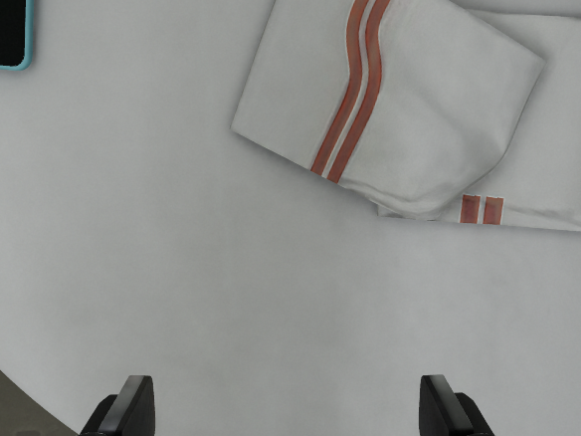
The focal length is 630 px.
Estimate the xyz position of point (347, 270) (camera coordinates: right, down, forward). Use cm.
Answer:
(4.2, 3.9, 46.9)

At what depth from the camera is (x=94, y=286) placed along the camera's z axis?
478mm

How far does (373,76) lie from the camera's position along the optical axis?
425 mm

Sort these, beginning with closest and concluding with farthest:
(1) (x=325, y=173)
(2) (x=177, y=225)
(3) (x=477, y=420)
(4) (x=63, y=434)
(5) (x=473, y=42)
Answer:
1. (3) (x=477, y=420)
2. (5) (x=473, y=42)
3. (1) (x=325, y=173)
4. (2) (x=177, y=225)
5. (4) (x=63, y=434)

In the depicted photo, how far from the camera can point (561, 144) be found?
0.443 metres

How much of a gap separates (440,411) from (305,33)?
0.320 meters

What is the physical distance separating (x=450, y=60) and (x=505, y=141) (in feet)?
0.231

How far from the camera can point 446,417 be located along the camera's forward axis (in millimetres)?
170

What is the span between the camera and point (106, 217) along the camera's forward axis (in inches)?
18.51

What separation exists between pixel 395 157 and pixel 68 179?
23.9 cm

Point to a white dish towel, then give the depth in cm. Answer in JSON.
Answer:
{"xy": [437, 90], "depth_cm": 41.1}

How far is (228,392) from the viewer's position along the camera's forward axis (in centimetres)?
48.6

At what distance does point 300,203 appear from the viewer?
464 millimetres

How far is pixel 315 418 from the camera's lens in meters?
0.487

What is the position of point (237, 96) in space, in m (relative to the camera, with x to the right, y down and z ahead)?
(-0.038, -0.088, 0.454)

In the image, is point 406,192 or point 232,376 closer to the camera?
point 406,192

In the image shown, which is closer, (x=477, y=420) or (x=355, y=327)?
(x=477, y=420)

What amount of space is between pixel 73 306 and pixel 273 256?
15.8 centimetres
